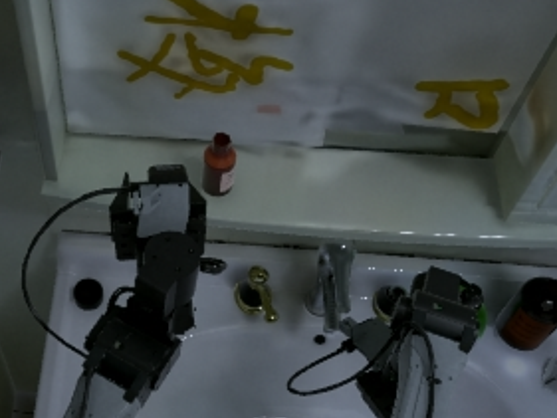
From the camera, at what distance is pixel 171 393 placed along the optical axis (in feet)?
4.647

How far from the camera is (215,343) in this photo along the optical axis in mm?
1433

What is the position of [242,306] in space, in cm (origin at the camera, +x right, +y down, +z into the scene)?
(-6.0, 16.0, 144.1)

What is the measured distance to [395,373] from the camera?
1.081 meters

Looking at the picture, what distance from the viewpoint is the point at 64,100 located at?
112.5 cm

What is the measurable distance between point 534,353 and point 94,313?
2.310ft

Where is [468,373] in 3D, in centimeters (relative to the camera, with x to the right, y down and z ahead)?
(29.3, 25.9, 145.4)

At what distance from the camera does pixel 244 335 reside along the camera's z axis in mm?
1442

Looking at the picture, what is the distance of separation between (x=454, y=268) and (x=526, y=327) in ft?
0.466

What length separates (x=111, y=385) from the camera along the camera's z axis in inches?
33.00

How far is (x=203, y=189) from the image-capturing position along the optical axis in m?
1.155

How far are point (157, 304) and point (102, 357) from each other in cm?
8.1

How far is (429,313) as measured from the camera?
3.227 ft

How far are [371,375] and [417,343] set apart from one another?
0.193m
